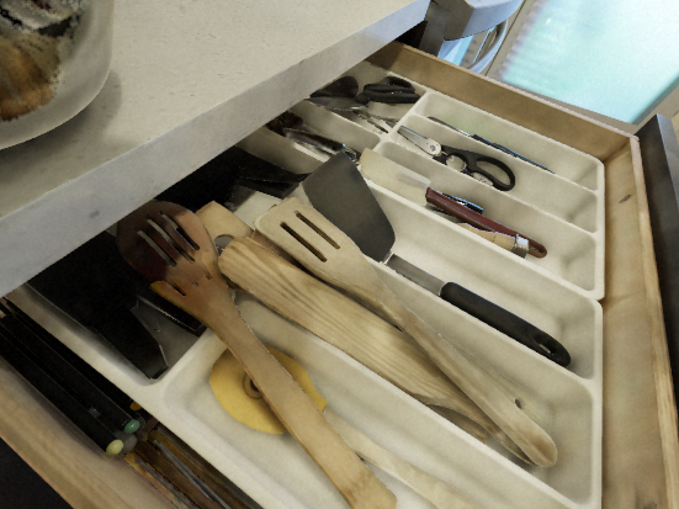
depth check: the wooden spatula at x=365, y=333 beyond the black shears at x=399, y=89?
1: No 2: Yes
1
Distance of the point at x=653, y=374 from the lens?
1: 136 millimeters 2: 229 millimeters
2
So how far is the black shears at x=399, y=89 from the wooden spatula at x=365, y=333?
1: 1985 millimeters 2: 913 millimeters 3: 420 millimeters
3
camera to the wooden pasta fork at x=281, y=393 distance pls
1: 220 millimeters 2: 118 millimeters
1
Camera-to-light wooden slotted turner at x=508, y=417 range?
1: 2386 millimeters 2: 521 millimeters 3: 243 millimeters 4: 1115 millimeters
3
